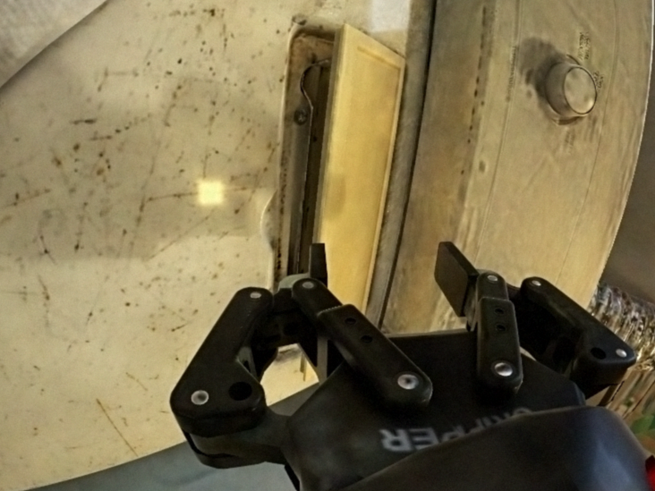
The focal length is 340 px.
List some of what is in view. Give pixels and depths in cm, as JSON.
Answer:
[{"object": "dryer control knob", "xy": [578, 96], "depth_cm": 16.3}]

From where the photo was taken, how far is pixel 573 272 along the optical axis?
234mm

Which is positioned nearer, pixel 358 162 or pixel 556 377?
pixel 556 377

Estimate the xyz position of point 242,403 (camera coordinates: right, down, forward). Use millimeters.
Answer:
(-20, 37, 71)

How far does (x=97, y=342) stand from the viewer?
14.5cm

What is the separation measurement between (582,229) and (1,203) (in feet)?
1.185

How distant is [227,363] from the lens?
0.083 meters

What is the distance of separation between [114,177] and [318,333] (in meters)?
0.109

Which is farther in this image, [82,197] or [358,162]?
[358,162]

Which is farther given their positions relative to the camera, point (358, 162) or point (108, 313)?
point (358, 162)

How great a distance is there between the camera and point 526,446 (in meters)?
0.035

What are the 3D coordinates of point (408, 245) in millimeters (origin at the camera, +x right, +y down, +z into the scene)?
(67, 0, 275)

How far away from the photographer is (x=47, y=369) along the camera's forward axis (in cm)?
12.7

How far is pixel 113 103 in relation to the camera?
11.4cm

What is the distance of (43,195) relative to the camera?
10.7 centimetres

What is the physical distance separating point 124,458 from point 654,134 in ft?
2.431

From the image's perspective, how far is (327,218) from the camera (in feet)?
0.593

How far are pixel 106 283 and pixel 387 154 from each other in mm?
191
